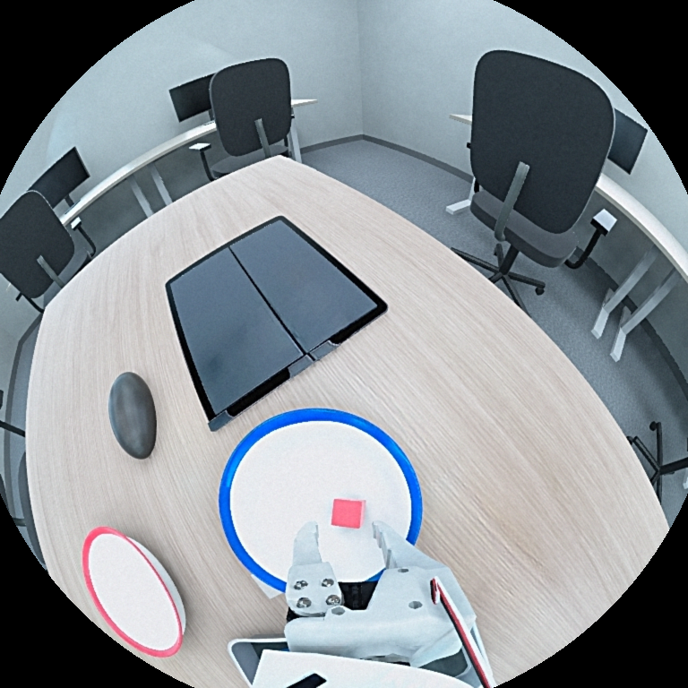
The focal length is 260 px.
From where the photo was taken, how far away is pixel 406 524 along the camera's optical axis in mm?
142

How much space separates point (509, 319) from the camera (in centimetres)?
25.2

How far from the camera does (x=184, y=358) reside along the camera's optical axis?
25.0 centimetres

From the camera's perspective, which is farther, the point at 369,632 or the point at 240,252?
the point at 240,252

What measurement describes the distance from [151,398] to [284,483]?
0.576 feet

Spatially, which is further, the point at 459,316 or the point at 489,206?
the point at 489,206

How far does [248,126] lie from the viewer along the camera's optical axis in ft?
3.189

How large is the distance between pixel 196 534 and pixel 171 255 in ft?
1.340

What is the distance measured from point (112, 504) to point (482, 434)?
39.1cm

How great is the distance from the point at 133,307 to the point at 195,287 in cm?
12.9

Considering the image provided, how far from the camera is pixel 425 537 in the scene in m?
0.156

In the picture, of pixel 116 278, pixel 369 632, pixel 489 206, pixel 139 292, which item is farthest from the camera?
pixel 489 206

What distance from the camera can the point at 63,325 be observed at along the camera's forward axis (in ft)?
1.015

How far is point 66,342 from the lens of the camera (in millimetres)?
284

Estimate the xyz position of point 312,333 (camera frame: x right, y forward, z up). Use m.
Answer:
(-0.031, 0.250, 0.010)

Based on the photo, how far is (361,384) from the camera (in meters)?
0.226

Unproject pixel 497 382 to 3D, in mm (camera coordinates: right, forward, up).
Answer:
(148, 217, -37)
